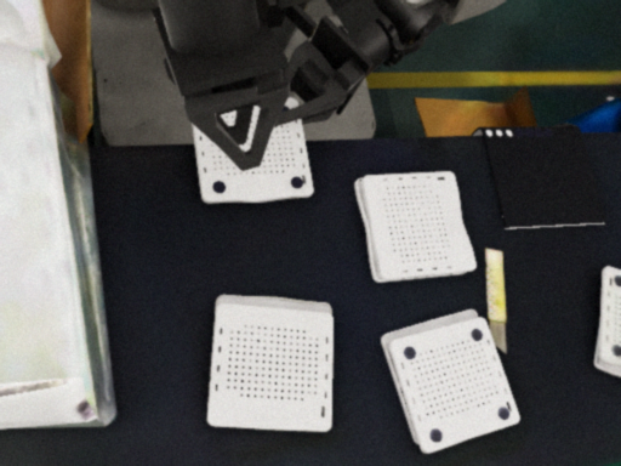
Prompt: How do the white plate near column 375, row 277 and pixel column 576, row 176 compare, which is closer to the camera?
Options: the white plate near column 375, row 277 | pixel column 576, row 176
Response: the white plate near column 375, row 277

Prompt: I want to know how far the yellow utility knife near column 496, row 276 is from the camera.
Options: 0.69 m | 1.29 m
Response: 0.69 m

Prompt: What is the depth value of pixel column 586, row 452?
Options: 1.07 m | 0.66 m | 1.74 m | 0.40 m
Response: 0.66 m

Prompt: What's the camera depth reading for pixel column 106, row 24?
Options: 1.20 m | 0.60 m
Response: 1.20 m

Prompt: From the camera, how far is pixel column 359, row 358?
Options: 0.62 m | 0.22 m | 1.03 m | 0.37 m
Response: 0.62 m

Prompt: depth from camera for the white tv box cover near column 220, row 404
Options: 1.00 m | 0.56 m | 3.22 m | 1.79 m
Response: 0.56 m

Prompt: Report the depth value at pixel column 296, row 149.
Options: 1.43 m | 0.65 m
Response: 0.65 m

